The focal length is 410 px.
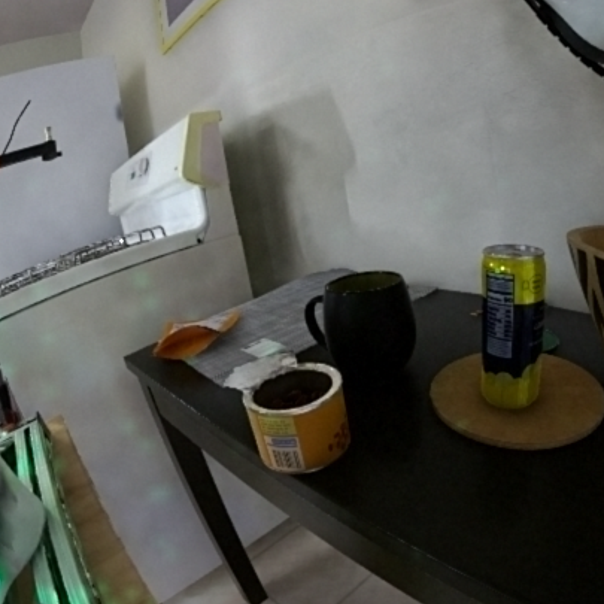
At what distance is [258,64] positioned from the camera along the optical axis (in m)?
0.95

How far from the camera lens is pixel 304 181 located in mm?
957

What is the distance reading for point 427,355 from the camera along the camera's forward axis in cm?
48.6

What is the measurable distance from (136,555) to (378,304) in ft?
3.00

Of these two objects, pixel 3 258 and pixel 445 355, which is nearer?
pixel 445 355

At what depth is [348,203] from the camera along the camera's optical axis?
0.87m

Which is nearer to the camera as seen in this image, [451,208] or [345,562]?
[451,208]

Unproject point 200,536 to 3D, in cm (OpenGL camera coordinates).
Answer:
(-29.1, -61.9, -96.7)

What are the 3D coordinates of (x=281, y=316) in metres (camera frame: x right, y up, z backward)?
(-0.037, -0.026, -0.728)

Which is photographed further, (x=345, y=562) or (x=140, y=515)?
(x=345, y=562)

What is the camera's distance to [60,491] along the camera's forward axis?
1.123ft

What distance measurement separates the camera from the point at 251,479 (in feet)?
1.48

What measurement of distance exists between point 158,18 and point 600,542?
1800 millimetres

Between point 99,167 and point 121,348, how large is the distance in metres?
0.96

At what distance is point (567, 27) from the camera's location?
268 mm

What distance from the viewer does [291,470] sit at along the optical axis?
1.048 feet

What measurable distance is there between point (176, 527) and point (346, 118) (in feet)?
3.43
